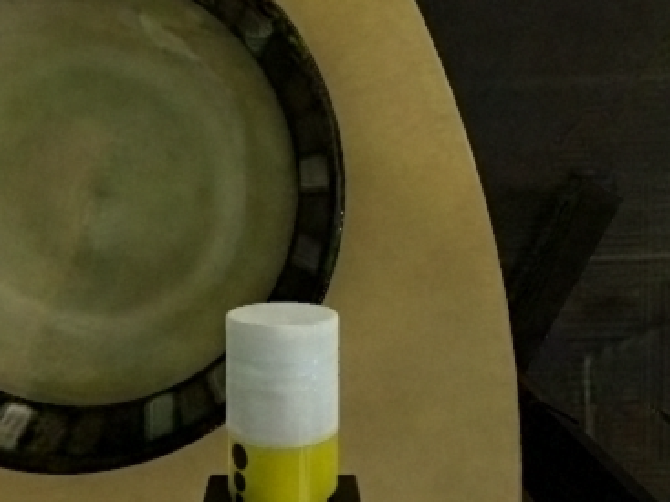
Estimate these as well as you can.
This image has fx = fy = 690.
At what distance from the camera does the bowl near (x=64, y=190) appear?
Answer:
28.2 cm
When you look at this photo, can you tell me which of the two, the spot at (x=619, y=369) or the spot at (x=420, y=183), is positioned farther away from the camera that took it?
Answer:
The spot at (x=619, y=369)
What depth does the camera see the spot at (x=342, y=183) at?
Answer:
23.5 cm
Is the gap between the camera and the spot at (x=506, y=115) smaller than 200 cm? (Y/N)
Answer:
Y
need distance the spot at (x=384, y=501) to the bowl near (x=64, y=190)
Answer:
19.4 cm
